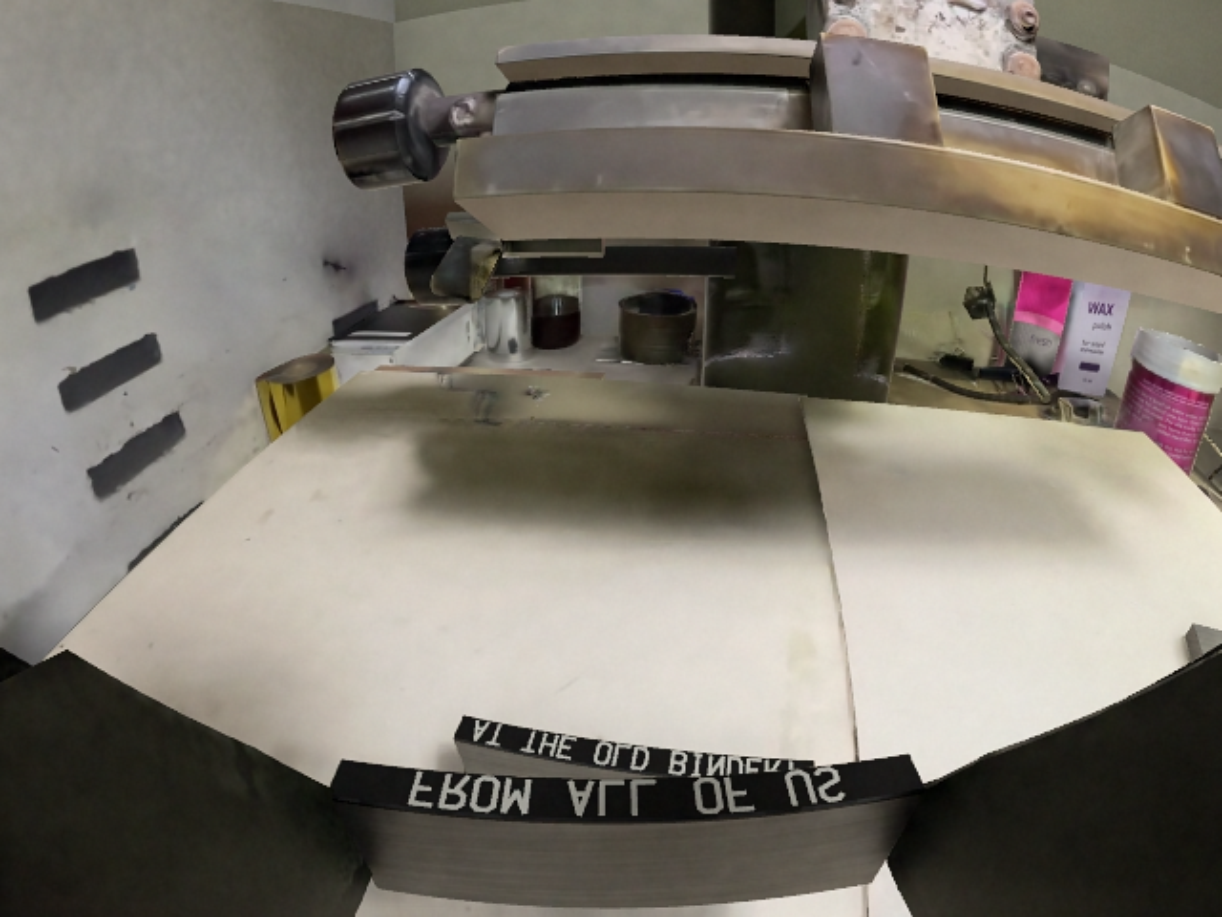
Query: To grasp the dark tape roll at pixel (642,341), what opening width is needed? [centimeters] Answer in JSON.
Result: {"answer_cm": 8.3}
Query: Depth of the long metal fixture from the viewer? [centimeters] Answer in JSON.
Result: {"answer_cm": 10.5}
